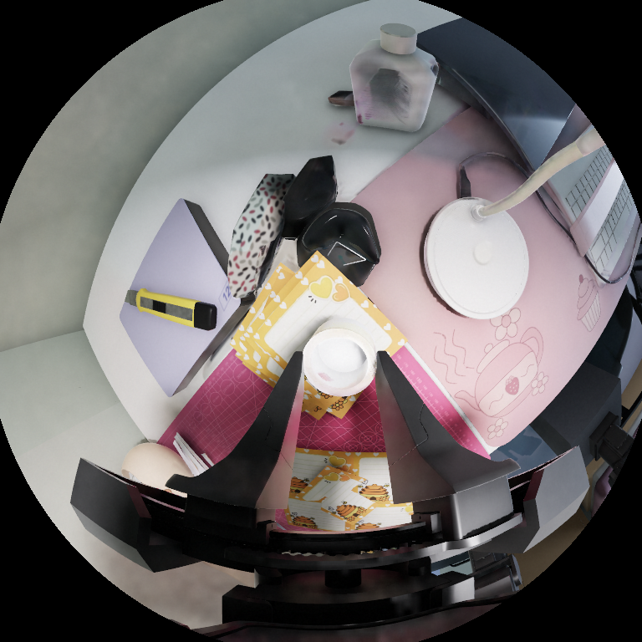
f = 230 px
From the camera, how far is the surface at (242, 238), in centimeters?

17.1

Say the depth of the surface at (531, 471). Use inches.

2.2

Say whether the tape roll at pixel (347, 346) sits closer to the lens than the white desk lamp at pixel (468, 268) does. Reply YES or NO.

YES.

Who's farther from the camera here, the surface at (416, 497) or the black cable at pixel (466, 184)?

black cable at pixel (466, 184)

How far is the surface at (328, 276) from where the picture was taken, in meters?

0.168

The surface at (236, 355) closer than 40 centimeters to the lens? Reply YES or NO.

YES.

